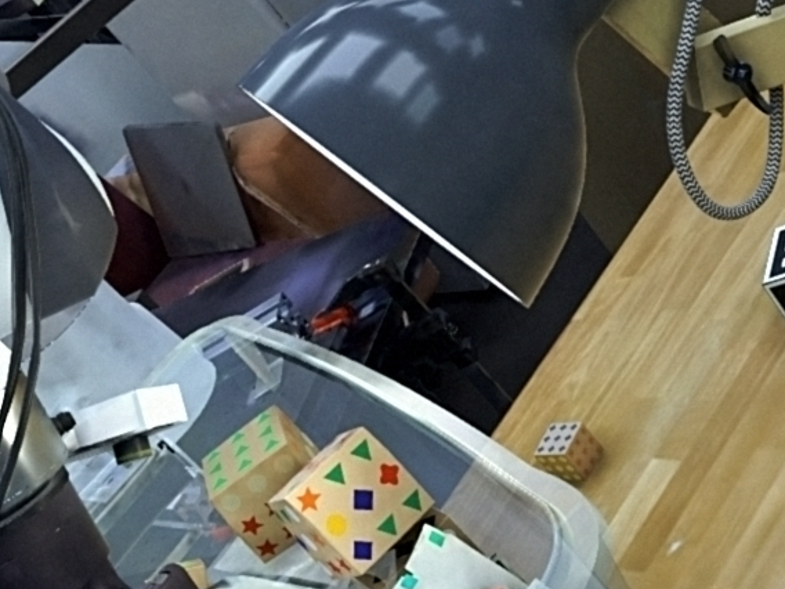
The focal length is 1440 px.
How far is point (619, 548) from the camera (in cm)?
94.5
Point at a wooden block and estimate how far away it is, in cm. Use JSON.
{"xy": [383, 498], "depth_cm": 74.7}
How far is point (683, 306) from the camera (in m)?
1.078
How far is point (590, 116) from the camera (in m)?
1.948
